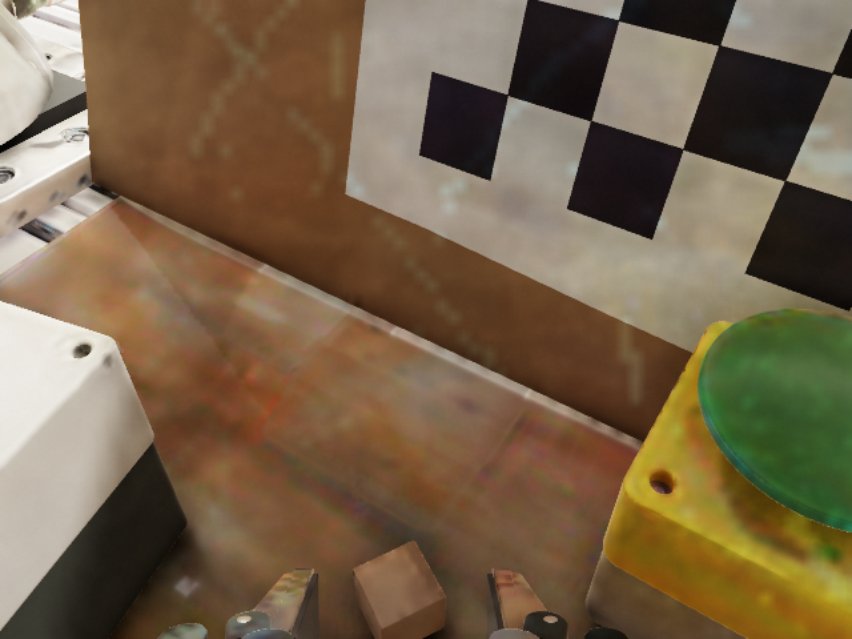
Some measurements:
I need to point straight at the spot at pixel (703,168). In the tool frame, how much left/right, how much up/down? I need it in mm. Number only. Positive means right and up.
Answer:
87, 118
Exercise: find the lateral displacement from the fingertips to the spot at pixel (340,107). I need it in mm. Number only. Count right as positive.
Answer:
-26
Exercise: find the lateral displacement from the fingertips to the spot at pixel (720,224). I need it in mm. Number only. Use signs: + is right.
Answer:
93
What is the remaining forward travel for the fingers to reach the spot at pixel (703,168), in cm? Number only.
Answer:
2.3
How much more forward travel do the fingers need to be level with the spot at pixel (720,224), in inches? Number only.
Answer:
1.0
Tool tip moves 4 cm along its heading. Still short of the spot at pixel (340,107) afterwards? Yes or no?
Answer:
yes
